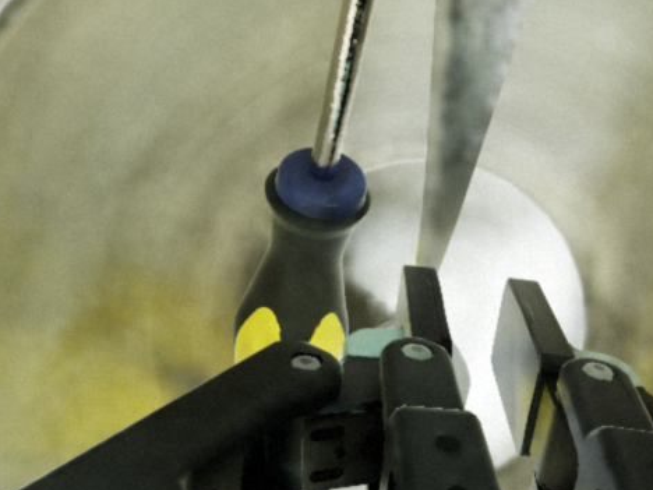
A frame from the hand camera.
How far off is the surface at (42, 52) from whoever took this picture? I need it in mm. 142mm
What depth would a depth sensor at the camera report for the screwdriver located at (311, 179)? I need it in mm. 170mm
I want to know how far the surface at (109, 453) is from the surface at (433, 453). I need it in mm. 39mm
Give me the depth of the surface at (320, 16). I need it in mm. 198mm
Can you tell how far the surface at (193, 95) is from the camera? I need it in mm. 198mm
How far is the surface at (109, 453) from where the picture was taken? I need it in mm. 96mm
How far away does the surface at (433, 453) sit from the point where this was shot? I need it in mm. 95mm
